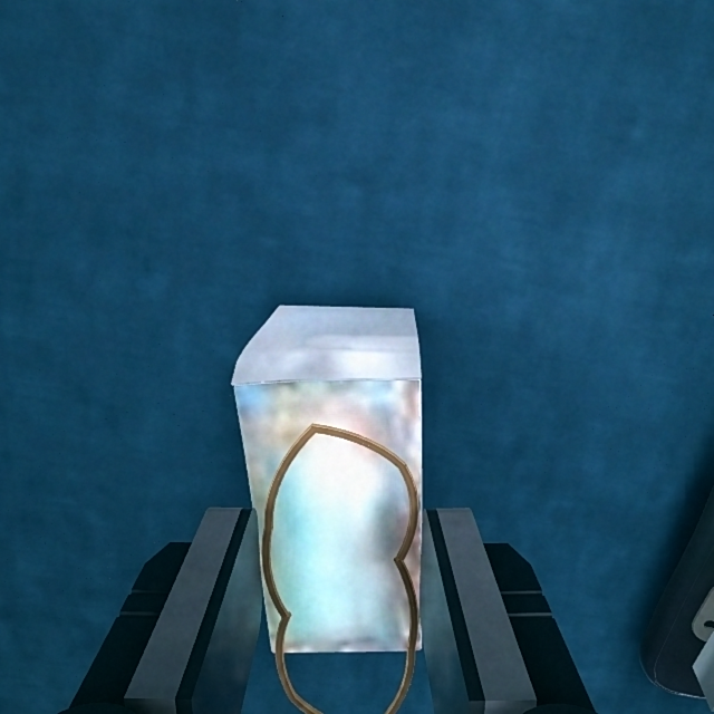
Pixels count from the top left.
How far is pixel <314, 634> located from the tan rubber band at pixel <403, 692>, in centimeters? 2.1
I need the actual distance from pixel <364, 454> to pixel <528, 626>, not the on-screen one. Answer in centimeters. 3.9
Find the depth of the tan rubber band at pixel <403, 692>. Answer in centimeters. 10.8
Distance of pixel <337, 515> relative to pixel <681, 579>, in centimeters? 9.6
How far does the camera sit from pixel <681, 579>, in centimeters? 15.6
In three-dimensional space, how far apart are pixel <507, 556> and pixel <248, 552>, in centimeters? 3.6
